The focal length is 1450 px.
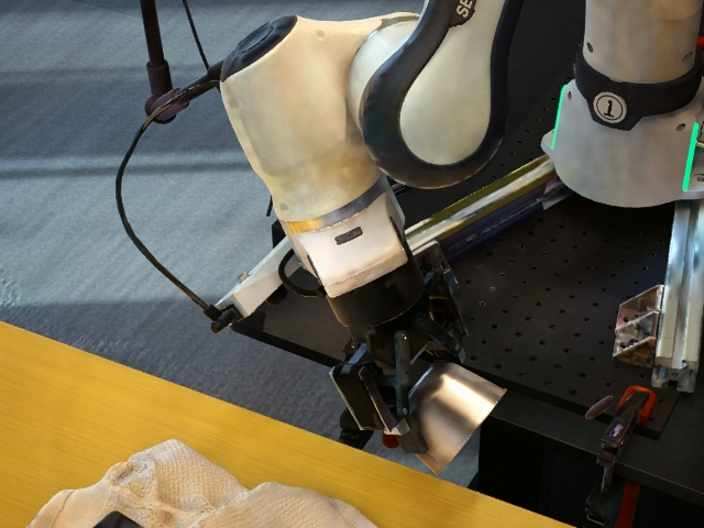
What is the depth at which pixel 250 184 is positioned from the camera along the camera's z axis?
287.6cm

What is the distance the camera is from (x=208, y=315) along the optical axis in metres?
1.11

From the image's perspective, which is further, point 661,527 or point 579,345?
point 661,527

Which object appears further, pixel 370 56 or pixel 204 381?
pixel 204 381

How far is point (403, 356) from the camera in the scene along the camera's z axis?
1124 millimetres

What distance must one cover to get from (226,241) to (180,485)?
1.51 meters

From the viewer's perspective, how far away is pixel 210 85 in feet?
4.03

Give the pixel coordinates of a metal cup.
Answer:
[453,391]

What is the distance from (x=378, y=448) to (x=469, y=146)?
4.608 feet

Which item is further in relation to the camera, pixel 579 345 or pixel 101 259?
pixel 101 259

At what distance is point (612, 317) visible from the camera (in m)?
1.44

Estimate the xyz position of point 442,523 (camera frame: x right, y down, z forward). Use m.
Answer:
(0.078, 0.223, 1.250)

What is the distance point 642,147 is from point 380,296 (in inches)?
18.52

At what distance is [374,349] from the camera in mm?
1111

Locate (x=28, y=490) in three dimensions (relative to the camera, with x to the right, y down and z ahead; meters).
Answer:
(-0.287, 0.200, 1.284)

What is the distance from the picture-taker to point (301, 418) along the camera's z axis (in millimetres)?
2374

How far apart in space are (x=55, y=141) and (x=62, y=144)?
0.78 inches

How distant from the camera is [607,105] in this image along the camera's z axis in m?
1.43
